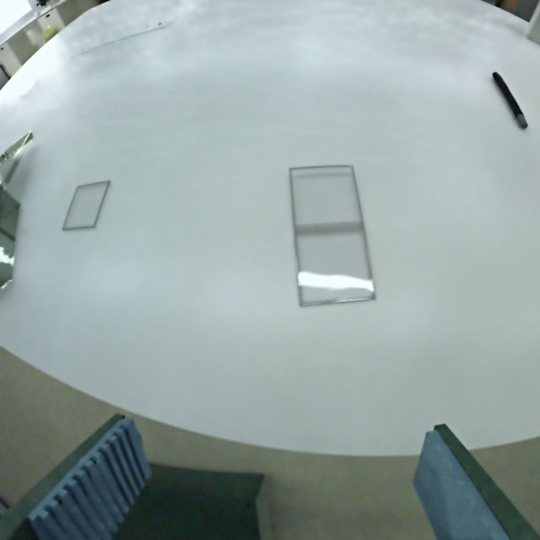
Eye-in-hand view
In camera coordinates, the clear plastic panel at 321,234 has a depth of 19.5 cm.
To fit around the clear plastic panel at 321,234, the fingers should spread 5.1 cm.
